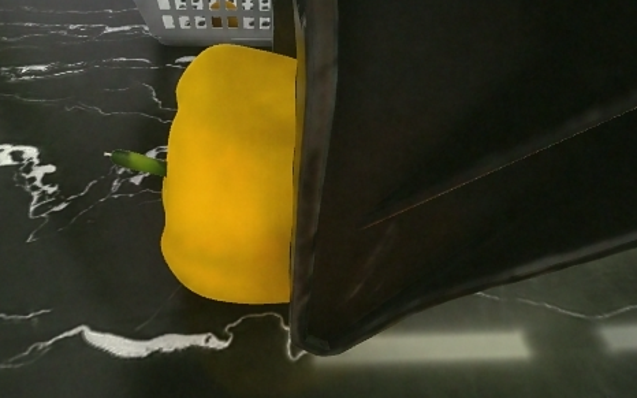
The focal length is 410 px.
What's the camera's distance to the surface at (492, 246)?

That's 0.079 metres.

What's the camera's distance to the surface at (453, 99)?

That's 0.066 metres.

What's the camera's distance to the surface at (104, 378)?

That's 0.117 metres.

What's the camera's distance to the surface at (228, 136)?

That's 0.089 metres.

What's the camera's distance to the surface at (123, 333)?

That's 0.128 metres.

What's the camera's distance to the surface at (218, 33)?

That's 0.268 metres.

how far away is the surface at (398, 275) from the camera in this shot

Estimated at 0.086 metres.

